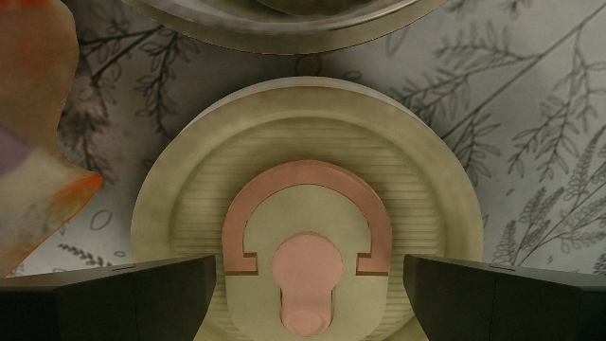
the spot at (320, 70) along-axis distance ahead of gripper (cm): 1.0
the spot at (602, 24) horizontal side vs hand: right
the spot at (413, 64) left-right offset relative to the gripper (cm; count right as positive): 3.4
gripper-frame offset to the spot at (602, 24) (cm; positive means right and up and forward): 9.2, 7.8, 0.8
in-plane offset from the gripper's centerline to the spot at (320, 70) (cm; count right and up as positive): 0.3, 6.4
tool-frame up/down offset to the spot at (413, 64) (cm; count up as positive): 6.6
